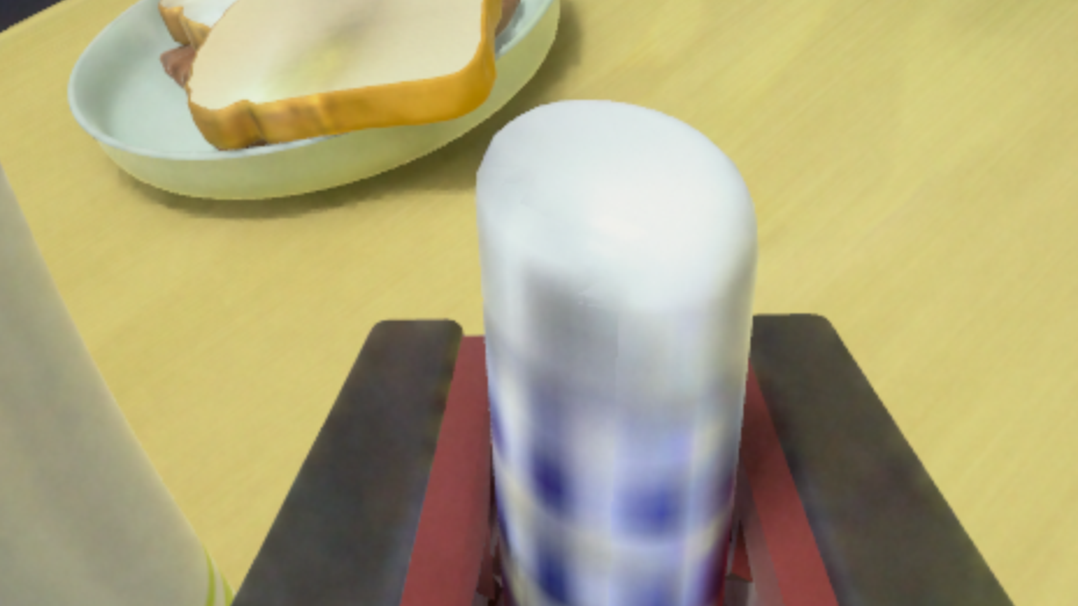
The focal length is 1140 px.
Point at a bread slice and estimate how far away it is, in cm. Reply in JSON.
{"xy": [393, 73], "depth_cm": 38.3}
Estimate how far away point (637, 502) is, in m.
0.044
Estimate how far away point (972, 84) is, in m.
0.399
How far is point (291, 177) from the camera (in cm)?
40.7
